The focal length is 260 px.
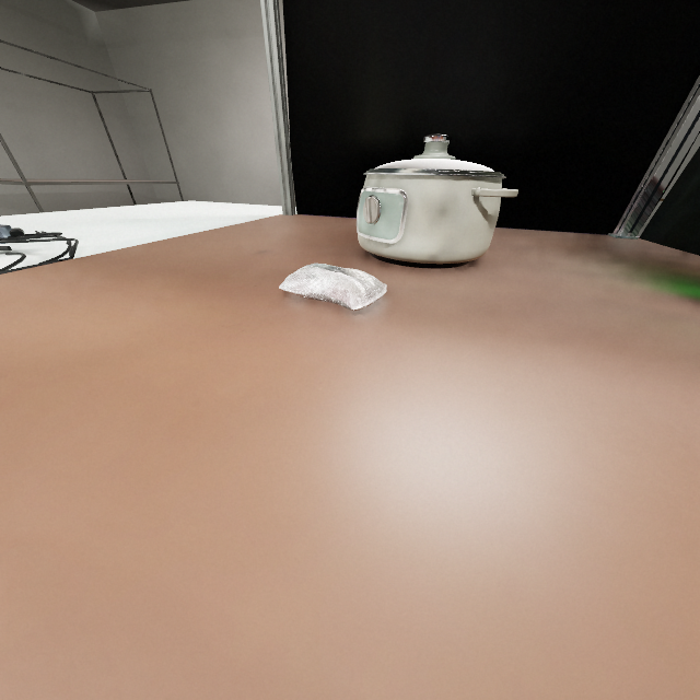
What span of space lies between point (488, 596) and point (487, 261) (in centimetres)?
52.9

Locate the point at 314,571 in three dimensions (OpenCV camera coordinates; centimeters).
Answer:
(-1.4, 8.7, 10.1)

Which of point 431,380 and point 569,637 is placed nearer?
point 569,637

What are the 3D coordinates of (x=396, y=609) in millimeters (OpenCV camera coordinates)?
(17, 93, 93)

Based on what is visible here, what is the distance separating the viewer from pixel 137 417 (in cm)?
16.2

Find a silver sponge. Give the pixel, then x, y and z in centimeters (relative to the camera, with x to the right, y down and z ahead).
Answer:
(307,278), at (-5.1, -8.6, 31.0)

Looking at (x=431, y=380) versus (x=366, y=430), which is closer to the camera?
(x=366, y=430)

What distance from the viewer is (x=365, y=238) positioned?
1.530ft

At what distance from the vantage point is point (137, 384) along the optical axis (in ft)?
0.614

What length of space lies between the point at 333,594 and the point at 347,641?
1.3 centimetres

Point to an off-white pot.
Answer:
[432,231]

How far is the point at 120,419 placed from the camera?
0.160 meters

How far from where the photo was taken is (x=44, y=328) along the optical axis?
0.249 metres

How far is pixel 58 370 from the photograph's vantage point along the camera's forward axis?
198 mm

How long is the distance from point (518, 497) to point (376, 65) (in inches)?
44.64

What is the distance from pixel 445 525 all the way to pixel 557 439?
9.6cm

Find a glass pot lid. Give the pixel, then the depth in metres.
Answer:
(439, 156), 0.418 metres

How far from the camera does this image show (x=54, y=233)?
0.564 metres

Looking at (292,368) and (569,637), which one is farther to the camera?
(292,368)

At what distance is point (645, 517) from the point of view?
121 millimetres
